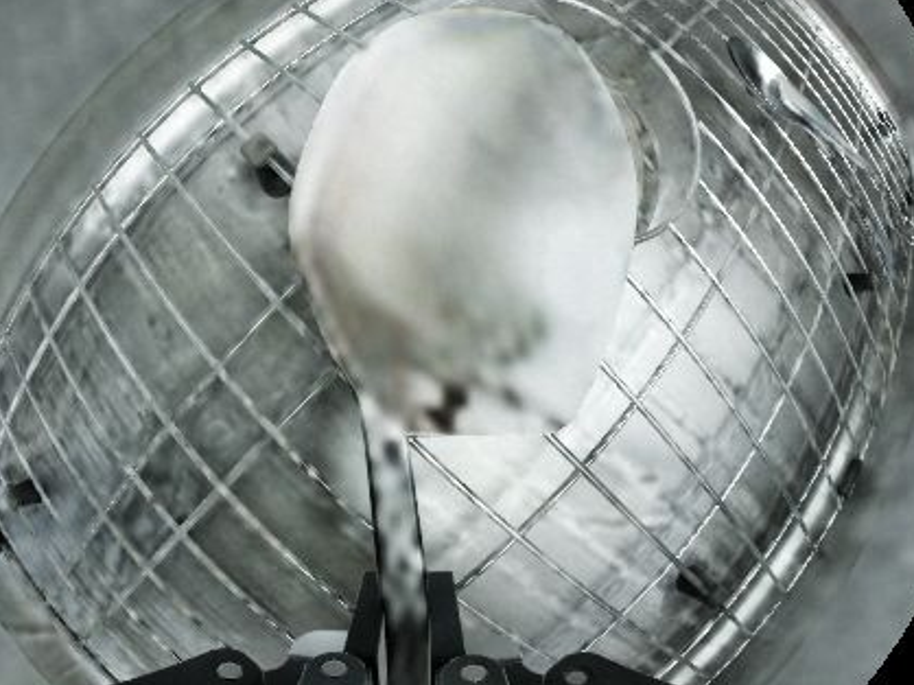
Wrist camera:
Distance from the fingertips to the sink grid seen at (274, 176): 139 mm.
